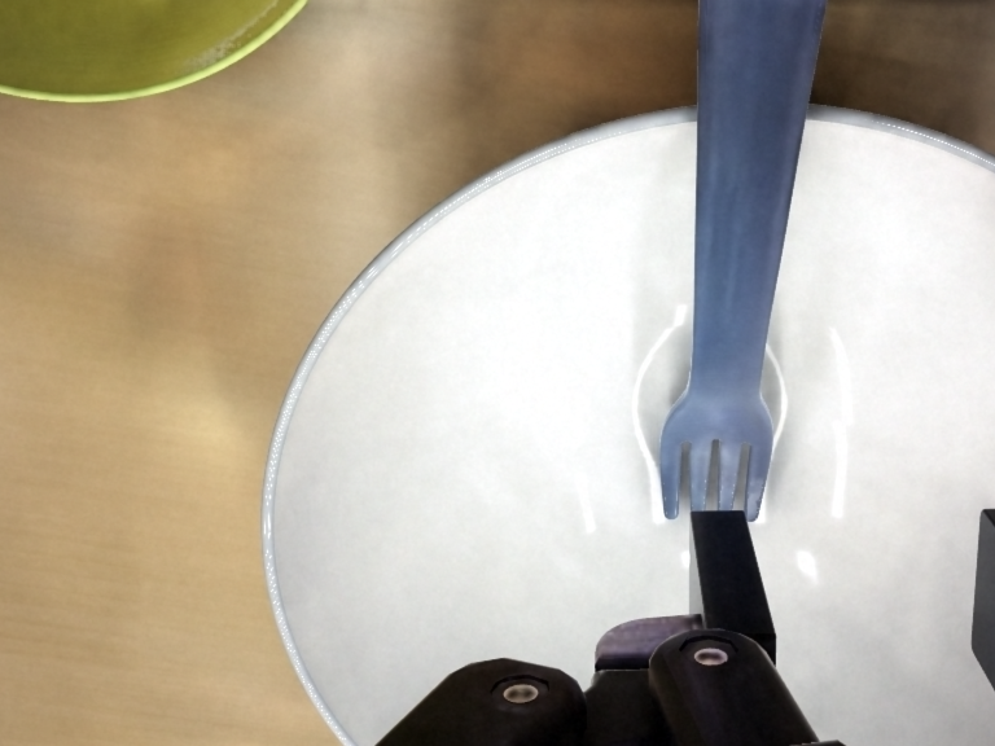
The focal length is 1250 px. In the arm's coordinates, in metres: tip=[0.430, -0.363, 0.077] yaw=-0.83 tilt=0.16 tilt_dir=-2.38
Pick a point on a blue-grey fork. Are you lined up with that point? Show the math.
Blue-grey fork: at (755, 184)
Where the gripper would land: (758, 271)
Offset right in the picture: about -0.009 m
Offset up in the picture: about 0.038 m
Picture right, in the arm's axes = (cos(yaw), sin(yaw)) = (cos(-0.83), sin(-0.83)) = (0.675, -0.738)
Picture up, in the arm's axes = (-sin(yaw), cos(yaw)) = (0.738, 0.675)
Move = offset right * picture right + offset up * picture up = -0.009 * (0.675, -0.738) + 0.038 * (0.738, 0.675) = (0.022, 0.032) m
Goal = tip + move = (0.430, -0.363) + (0.022, 0.032) = (0.452, -0.331) m
Length of the move = sqrt(0.022^2 + 0.032^2) = 0.039 m
Lined up (within 0.02 m)? 0.039 >= 0.02, so no
